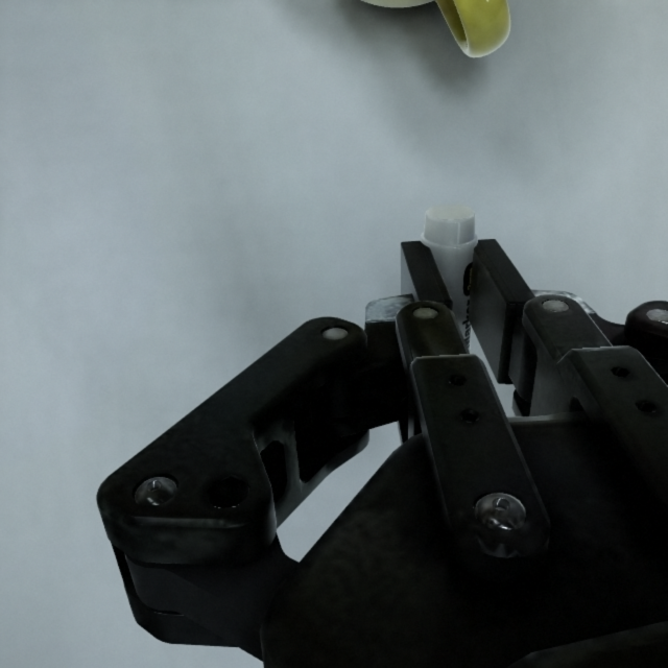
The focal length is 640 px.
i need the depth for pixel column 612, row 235 0.281 m
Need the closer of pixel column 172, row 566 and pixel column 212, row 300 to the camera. Pixel column 172, row 566
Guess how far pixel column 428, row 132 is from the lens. 0.284 m
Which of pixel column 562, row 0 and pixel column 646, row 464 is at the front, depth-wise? Pixel column 646, row 464
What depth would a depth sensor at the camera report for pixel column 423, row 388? 0.097 m
